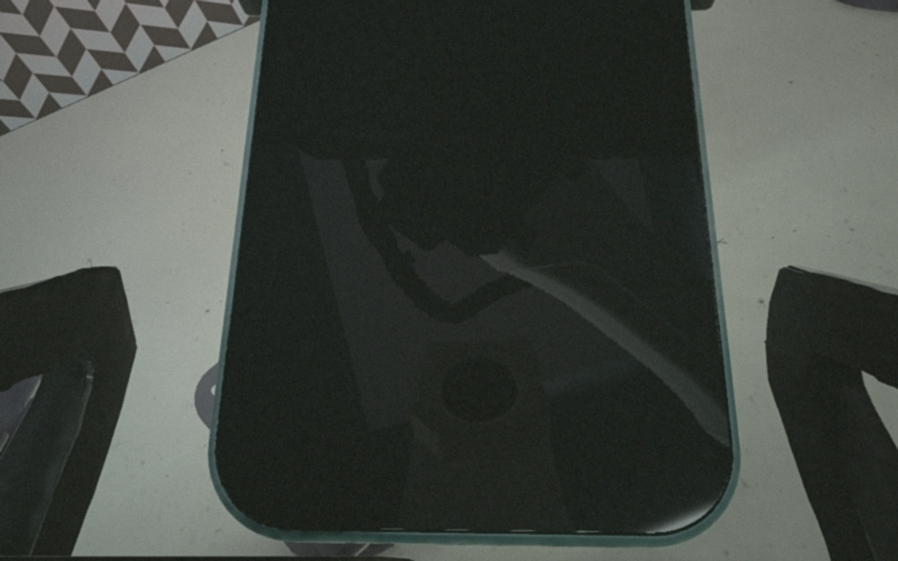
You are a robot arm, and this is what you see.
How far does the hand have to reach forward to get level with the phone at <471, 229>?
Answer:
0.7 cm.
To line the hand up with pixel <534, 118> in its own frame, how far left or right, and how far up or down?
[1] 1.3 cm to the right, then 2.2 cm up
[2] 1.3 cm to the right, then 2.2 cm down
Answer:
[1] 1.3 cm to the right, then 2.2 cm up
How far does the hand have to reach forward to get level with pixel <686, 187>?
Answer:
1.1 cm.
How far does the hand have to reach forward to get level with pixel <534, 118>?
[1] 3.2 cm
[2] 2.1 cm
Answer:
[2] 2.1 cm
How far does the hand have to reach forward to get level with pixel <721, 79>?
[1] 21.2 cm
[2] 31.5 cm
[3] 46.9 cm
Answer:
[2] 31.5 cm
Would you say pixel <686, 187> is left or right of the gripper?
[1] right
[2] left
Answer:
[1] right
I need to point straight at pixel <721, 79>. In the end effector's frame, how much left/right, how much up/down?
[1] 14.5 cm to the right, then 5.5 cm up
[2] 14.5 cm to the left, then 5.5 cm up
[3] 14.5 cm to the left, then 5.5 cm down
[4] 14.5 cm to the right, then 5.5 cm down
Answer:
[4] 14.5 cm to the right, then 5.5 cm down
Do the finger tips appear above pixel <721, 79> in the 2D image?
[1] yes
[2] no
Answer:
[2] no
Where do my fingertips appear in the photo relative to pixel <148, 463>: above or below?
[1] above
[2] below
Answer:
[1] above
